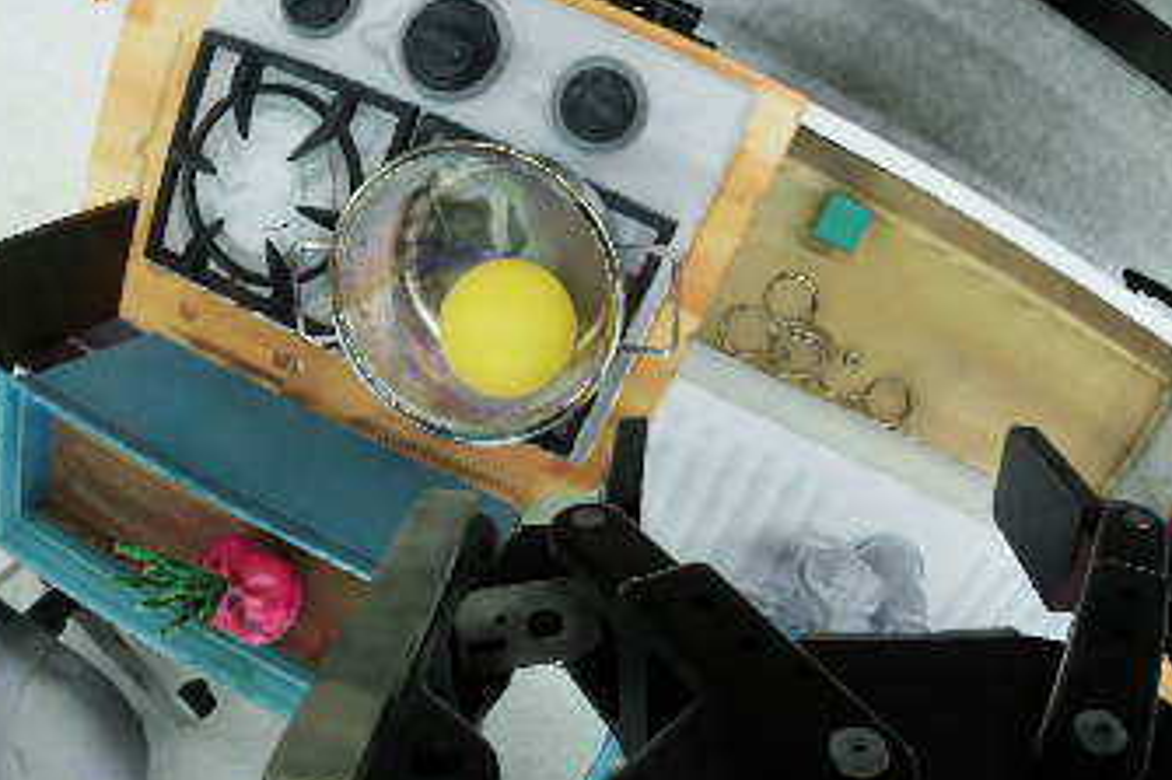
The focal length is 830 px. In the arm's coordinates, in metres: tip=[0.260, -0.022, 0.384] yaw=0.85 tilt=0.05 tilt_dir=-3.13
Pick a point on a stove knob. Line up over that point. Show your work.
Stove knob: at (439, 36)
Where the gripper would land: (758, 220)
Gap right in the picture ≈ -0.154 m
Gap up in the picture ≈ 0.104 m
Picture right, in the arm's axes = (cos(yaw), sin(yaw)) = (cos(0.85), sin(0.85)) = (0.660, 0.751)
Picture up, in the arm's axes = (-sin(yaw), cos(yaw)) = (-0.751, 0.660)
Move = gap right × picture right + gap up × picture up = -0.154 × (0.660, 0.751) + 0.104 × (-0.751, 0.660) = (-0.180, -0.047) m
Target = tip + move = (0.260, -0.022) + (-0.180, -0.047) = (0.080, -0.069) m
Length of the move = √((-0.180)² + (-0.047)²) = 0.186 m
Lined up to begin with (within 0.02 m)? 0.186 ≥ 0.02, so no
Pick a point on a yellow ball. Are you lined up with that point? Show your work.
Yellow ball: at (484, 327)
Where the gripper would land: (758, 220)
Gap right in the picture ≈ -0.118 m
Gap up in the picture ≈ -0.020 m
Picture right, in the arm's axes = (cos(yaw), sin(yaw)) = (cos(0.85), sin(0.85)) = (0.660, 0.751)
Picture up, in the arm's axes = (-sin(yaw), cos(yaw)) = (-0.751, 0.660)
Move = gap right × picture right + gap up × picture up = -0.118 × (0.660, 0.751) + (-0.020) × (-0.751, 0.660) = (-0.063, -0.102) m
Target = tip + move = (0.260, -0.022) + (-0.063, -0.102) = (0.197, -0.124) m
Length of the move = √((-0.063)² + (-0.102)²) = 0.120 m
Lined up (within 0.02 m)? 0.120 ≥ 0.02, so no
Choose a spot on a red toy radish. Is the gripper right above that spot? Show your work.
Red toy radish: at (218, 578)
Where the gripper would land: (758, 220)
Gap right in the picture ≈ -0.223 m
Gap up in the picture ≈ -0.107 m
Picture right, in the arm's axes = (cos(yaw), sin(yaw)) = (cos(0.85), sin(0.85)) = (0.660, 0.751)
Picture up, in the arm's axes = (-sin(yaw), cos(yaw)) = (-0.751, 0.660)
Move = gap right × picture right + gap up × picture up = -0.223 × (0.660, 0.751) + (-0.107) × (-0.751, 0.660) = (-0.067, -0.238) m
Target = tip + move = (0.260, -0.022) + (-0.067, -0.238) = (0.193, -0.260) m
Length of the move = √((-0.067)² + (-0.238)²) = 0.247 m
Lined up (within 0.02 m)? 0.247 ≥ 0.02, so no
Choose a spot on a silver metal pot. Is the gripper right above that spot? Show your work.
Silver metal pot: at (467, 218)
Where the gripper would land: (758, 220)
Gap right in the picture ≈ -0.143 m
Gap up in the picture ≈ 0.016 m
Picture right, in the arm's axes = (cos(yaw), sin(yaw)) = (cos(0.85), sin(0.85)) = (0.660, 0.751)
Picture up, in the arm's axes = (-sin(yaw), cos(yaw)) = (-0.751, 0.660)
Move = gap right × picture right + gap up × picture up = -0.143 × (0.660, 0.751) + 0.016 × (-0.751, 0.660) = (-0.106, -0.097) m
Target = tip + move = (0.260, -0.022) + (-0.106, -0.097) = (0.154, -0.119) m
Length of the move = √((-0.106)² + (-0.097)²) = 0.144 m
Lined up (within 0.02 m)? 0.144 ≥ 0.02, so no
